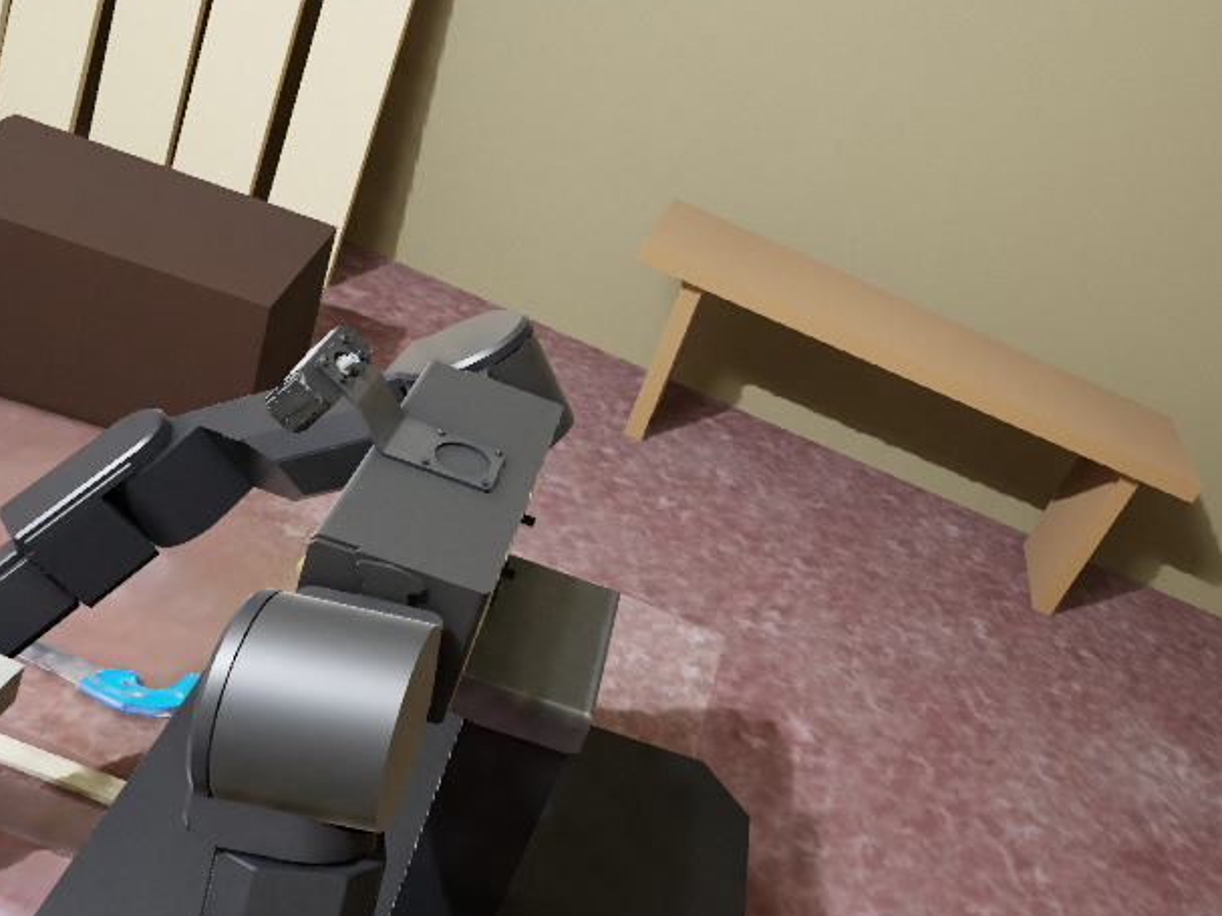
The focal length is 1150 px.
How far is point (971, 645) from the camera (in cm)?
226.2
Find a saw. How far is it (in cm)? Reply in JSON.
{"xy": [166, 703], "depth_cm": 140.7}
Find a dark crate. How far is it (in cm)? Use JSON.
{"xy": [65, 274], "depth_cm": 166.9}
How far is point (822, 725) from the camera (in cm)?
188.4
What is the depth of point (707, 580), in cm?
209.5
